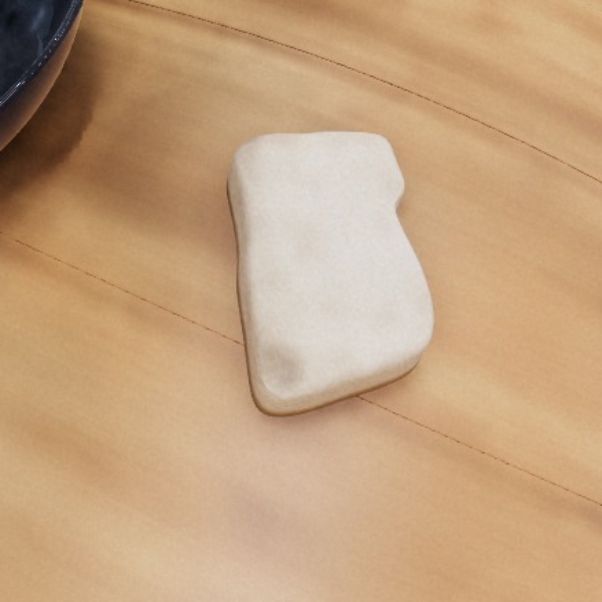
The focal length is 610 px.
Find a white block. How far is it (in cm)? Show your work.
Pixel: (316, 308)
Edges: (236, 281), (416, 256)
Span in the image = sqrt((416 - 236)^2 + (281 - 256)^2) = 182 px
Real span: about 6.7 cm
Distance = focal length * real span / span in the image = 610 * 6.7 / 182 = 22.5 cm
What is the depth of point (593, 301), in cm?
25.4
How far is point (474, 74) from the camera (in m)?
0.282
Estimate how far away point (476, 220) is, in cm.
25.7
